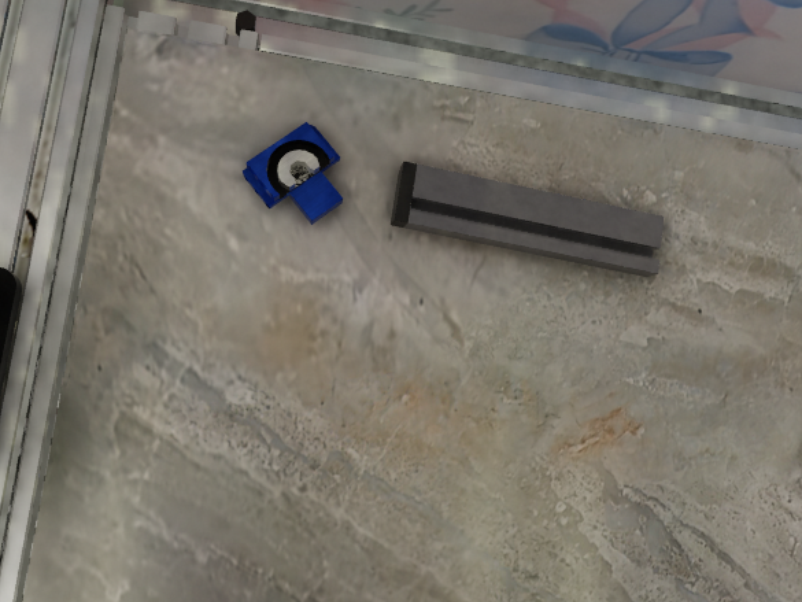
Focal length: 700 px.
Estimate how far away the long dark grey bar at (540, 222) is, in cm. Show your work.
Real size ≈ 16.0 cm
Endpoints: (394, 192), (660, 248)
Apparent size = √((660 − 394)² + (248 − 192)²) = 272 px
Distance from the camera = focal length × real size ÷ apparent size = 700 × 16.0 ÷ 272 = 41.2 cm
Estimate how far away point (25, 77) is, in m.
0.385
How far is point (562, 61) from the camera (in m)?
0.478
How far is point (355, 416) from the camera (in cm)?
38.2
